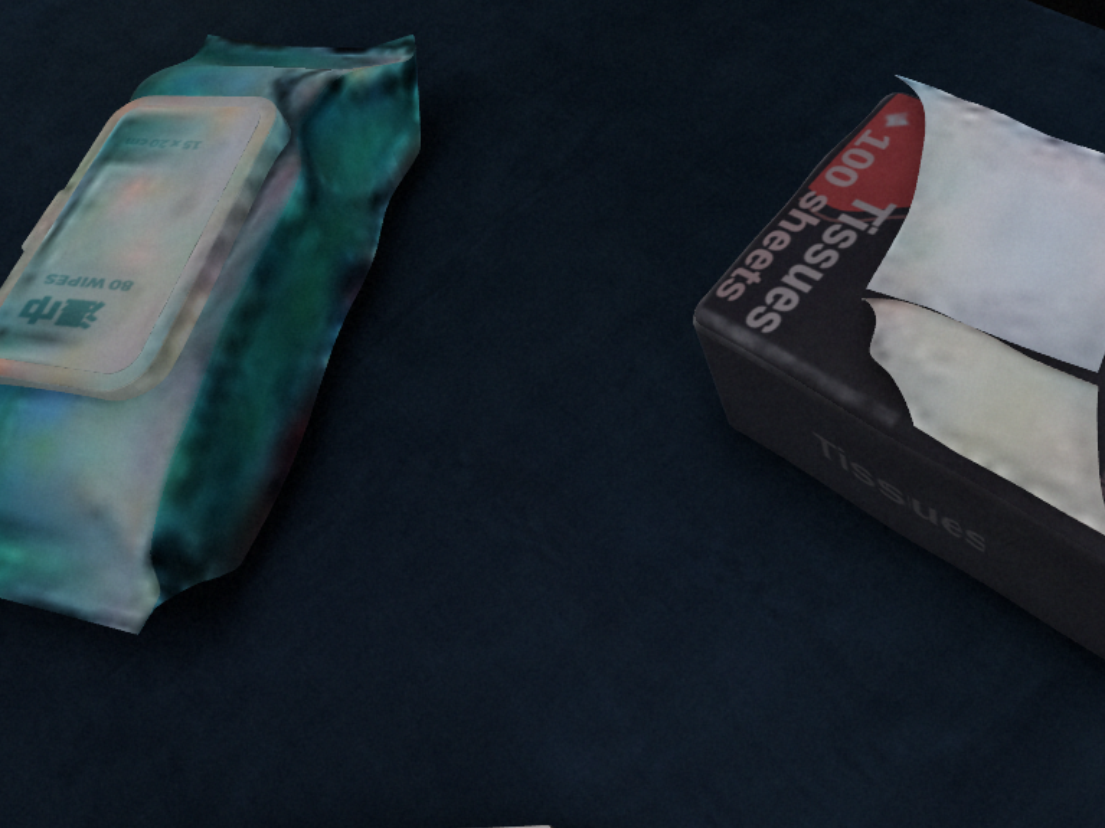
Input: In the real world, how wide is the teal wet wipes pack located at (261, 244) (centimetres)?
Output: 9 cm
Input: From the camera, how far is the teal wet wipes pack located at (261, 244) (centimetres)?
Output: 32 cm
